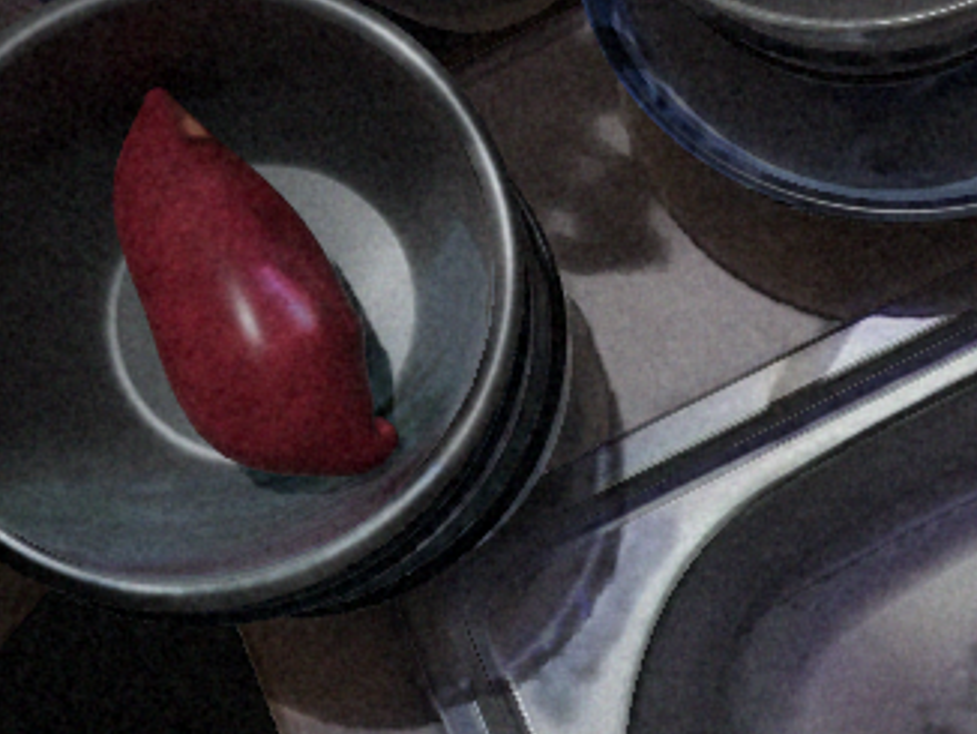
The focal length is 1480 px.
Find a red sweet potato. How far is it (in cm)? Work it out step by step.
Pixel: (274, 381)
Endpoints: (175, 99), (309, 476)
Span in pixels = sqrt((309 - 175)**2 + (476 - 99)**2) = 400 px
Real span ~ 9.5 cm
Depth = focal length * real span / span in pixels = 1480 * 9.5 / 400 = 35.1 cm
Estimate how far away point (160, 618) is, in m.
0.32
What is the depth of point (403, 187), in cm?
36.9
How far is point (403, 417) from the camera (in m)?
0.36
